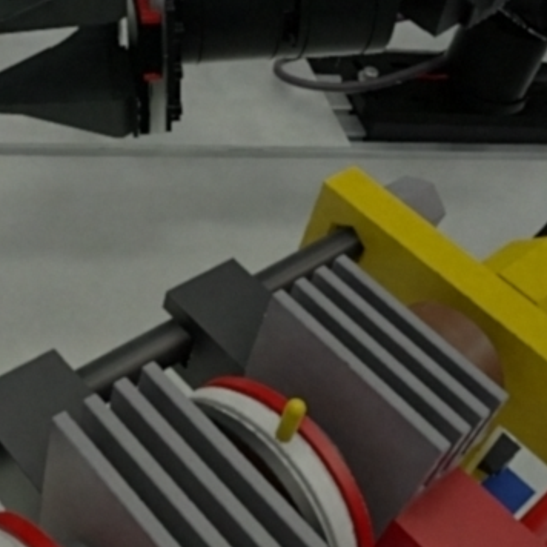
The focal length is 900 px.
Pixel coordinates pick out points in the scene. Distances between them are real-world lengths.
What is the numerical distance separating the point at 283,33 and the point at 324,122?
194 mm

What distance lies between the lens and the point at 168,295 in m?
0.242

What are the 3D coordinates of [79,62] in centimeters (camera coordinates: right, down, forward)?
(-9.2, -10.1, 42.0)

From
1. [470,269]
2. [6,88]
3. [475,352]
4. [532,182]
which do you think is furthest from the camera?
[532,182]

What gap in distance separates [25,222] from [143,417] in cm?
34.1

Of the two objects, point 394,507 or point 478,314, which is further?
point 478,314

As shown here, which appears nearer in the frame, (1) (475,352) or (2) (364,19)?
(1) (475,352)

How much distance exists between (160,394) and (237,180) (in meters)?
0.391

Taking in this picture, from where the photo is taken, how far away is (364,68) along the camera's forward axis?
63.7 cm

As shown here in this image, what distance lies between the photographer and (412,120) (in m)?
0.619

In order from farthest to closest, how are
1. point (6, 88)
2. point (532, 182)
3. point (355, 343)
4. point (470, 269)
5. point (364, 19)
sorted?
point (532, 182)
point (364, 19)
point (6, 88)
point (470, 269)
point (355, 343)

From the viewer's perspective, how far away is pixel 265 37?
16.47 inches

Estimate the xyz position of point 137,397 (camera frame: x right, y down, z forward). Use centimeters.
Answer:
(-2.8, 2.5, 18.0)

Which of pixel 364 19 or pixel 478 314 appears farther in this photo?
pixel 364 19

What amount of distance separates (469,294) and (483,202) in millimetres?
361

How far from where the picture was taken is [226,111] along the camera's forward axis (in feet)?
1.963

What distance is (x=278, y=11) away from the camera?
41.2cm

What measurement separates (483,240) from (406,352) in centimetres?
39.2

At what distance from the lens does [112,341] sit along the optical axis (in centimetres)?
45.0

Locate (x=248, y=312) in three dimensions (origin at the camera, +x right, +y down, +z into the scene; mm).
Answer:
(-7, 11, 244)

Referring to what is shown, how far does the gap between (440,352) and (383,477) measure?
0.104 feet

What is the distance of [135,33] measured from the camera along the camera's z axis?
0.381 m

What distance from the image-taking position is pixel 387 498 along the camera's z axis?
209 mm
